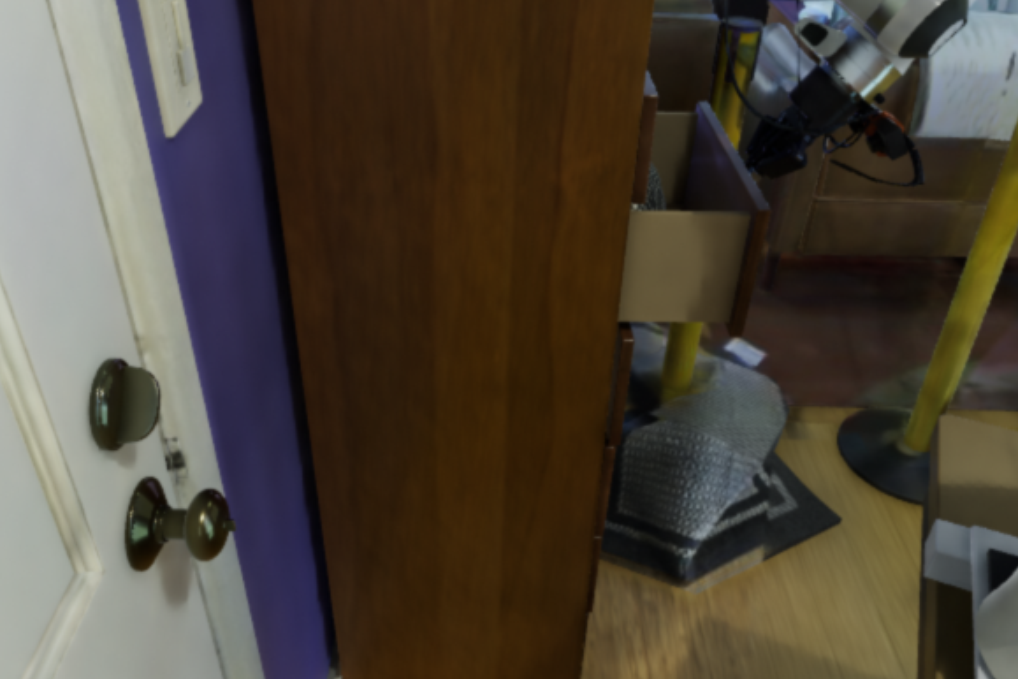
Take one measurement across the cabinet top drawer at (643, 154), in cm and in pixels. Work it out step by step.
True span ~ 12.7 cm
Endpoints: (638, 203), (652, 84)
Span in the image = sqrt((652 - 638)**2 + (203 - 84)**2) = 120 px
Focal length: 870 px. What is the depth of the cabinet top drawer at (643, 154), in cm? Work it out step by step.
Depth = focal length * true span / span in the image = 870 * 12.7 / 120 = 92.1 cm
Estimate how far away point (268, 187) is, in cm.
98.9
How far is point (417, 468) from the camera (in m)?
1.175
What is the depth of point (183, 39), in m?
0.672
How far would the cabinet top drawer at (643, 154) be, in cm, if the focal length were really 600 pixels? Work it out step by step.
Depth = focal length * true span / span in the image = 600 * 12.7 / 120 = 63.5 cm
